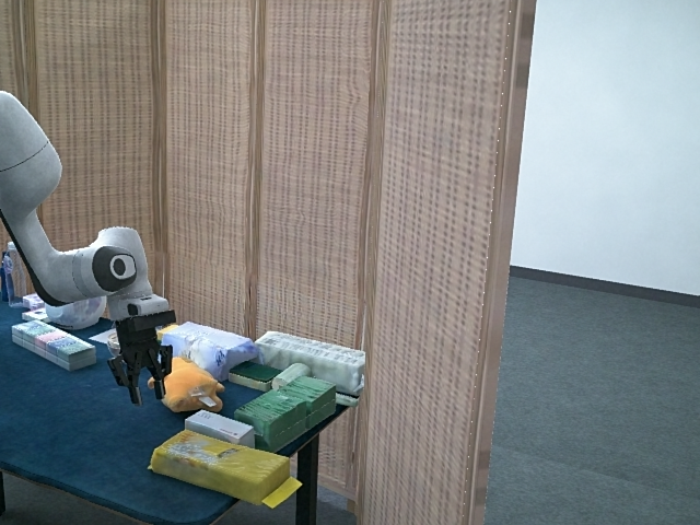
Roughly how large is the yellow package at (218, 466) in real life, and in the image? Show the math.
True size ≈ 27.8 cm
Edges: (155, 449), (298, 488)
Size in pixels = √((298 − 155)² + (488 − 449)²) = 148 px
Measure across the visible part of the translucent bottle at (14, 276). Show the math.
True size ≈ 18.3 cm
Edges: (10, 246), (19, 307)
Size in pixels = √((19 − 10)² + (307 − 246)²) = 62 px
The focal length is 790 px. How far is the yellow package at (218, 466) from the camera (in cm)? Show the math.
Distance from the camera = focal length × true size / size in pixels = 790 × 27.8 / 148 = 148.4 cm
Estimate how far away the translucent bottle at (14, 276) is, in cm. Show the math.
Distance from the camera = focal length × true size / size in pixels = 790 × 18.3 / 62 = 233.2 cm
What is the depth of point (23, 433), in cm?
161.2
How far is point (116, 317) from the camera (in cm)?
152.3
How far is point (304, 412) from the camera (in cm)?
165.3
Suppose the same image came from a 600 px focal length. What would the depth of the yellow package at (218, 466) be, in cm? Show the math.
Distance from the camera = focal length × true size / size in pixels = 600 × 27.8 / 148 = 112.7 cm
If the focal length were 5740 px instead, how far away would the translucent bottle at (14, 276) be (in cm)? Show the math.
Distance from the camera = focal length × true size / size in pixels = 5740 × 18.3 / 62 = 1694.2 cm
